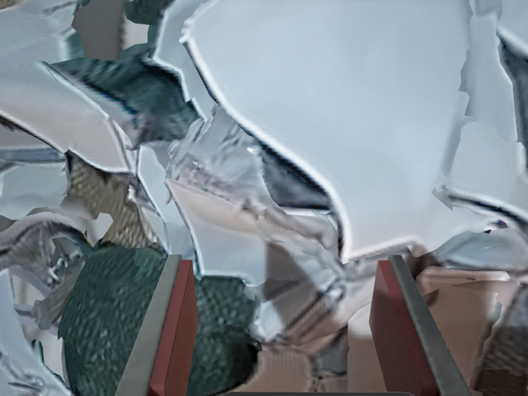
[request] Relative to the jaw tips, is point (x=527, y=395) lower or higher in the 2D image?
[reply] Lower.
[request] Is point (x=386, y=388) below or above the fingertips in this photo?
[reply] Below.
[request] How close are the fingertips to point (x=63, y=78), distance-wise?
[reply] Roughly 16.0 centimetres.
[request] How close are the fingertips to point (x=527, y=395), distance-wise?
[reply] Roughly 16.9 centimetres.
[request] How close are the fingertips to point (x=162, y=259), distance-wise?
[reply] Roughly 11.4 centimetres.
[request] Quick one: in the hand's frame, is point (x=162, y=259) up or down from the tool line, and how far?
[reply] 5.3 centimetres down.
